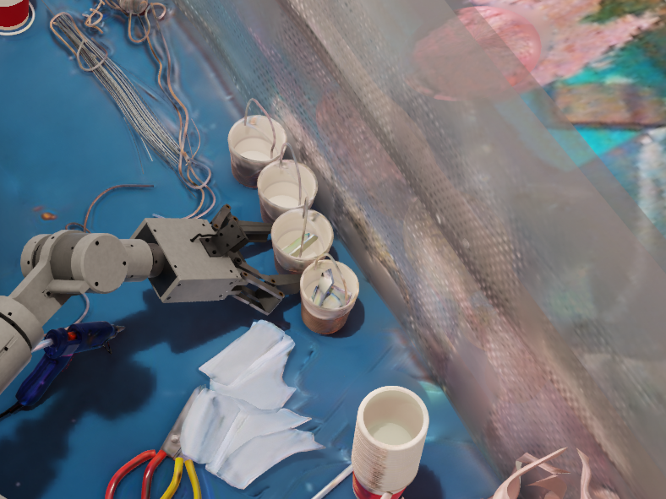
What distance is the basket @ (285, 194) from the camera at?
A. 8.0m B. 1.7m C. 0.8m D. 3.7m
B.

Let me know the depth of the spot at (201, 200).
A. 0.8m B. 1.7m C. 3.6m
B.

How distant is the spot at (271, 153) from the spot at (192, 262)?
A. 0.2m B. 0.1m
A.

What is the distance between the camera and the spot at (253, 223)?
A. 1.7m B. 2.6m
A.

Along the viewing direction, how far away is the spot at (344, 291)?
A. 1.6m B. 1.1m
A.

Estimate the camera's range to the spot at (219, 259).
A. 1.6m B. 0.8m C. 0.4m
A.

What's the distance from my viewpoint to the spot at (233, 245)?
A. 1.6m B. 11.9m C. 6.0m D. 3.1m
A.

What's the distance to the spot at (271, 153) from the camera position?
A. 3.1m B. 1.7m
B.

